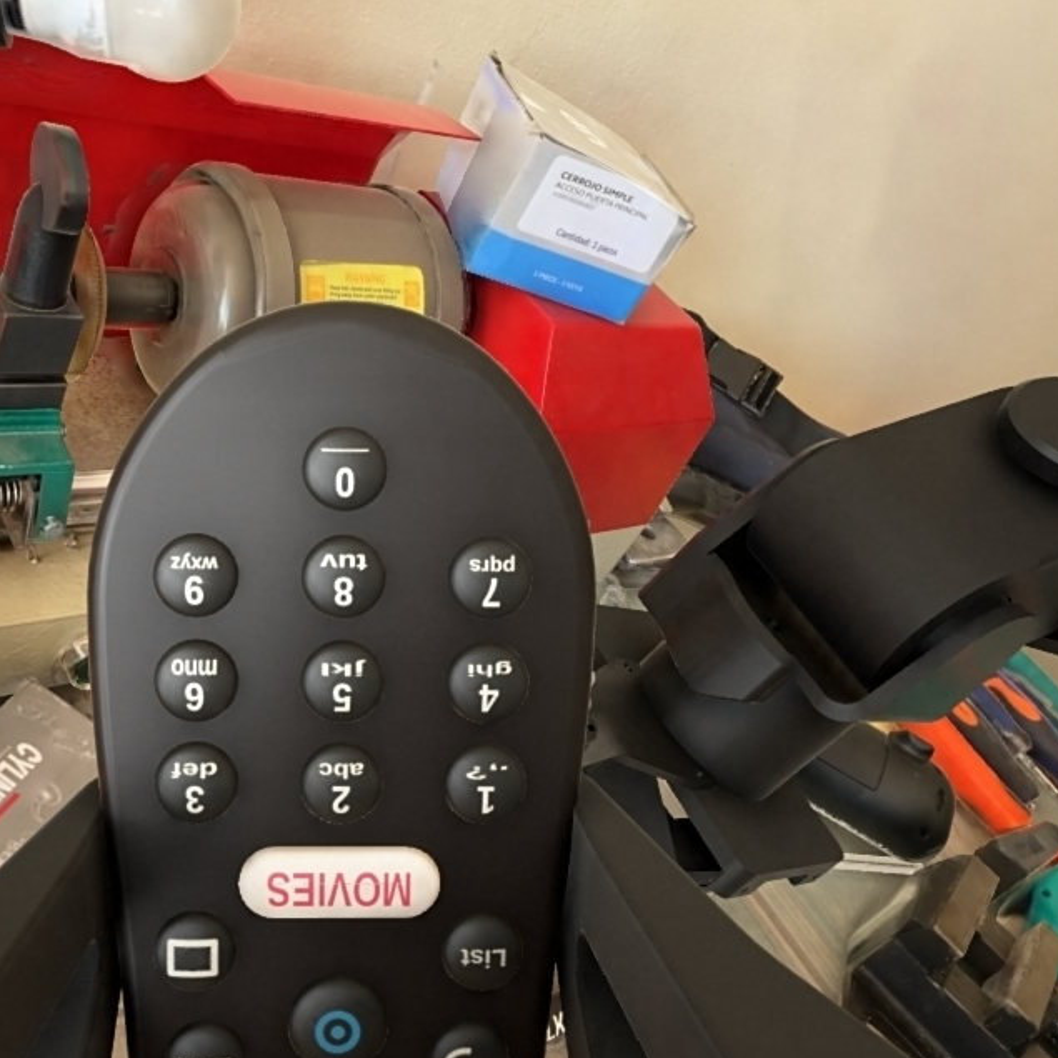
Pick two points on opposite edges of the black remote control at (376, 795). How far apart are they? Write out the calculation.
Real span ≈ 4.3 cm
Edges: (99, 795), (578, 795)
Apparent span = 578 - 99 = 479 px
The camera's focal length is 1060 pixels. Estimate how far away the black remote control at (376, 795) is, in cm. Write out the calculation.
Depth = focal length · real span / apparent span = 1060 · 4.3 / 479 = 9.5 cm
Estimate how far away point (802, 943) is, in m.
0.485
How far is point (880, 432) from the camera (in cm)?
31.8
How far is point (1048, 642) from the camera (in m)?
0.341
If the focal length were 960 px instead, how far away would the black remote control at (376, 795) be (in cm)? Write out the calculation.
Depth = focal length · real span / apparent span = 960 · 4.3 / 479 = 8.6 cm
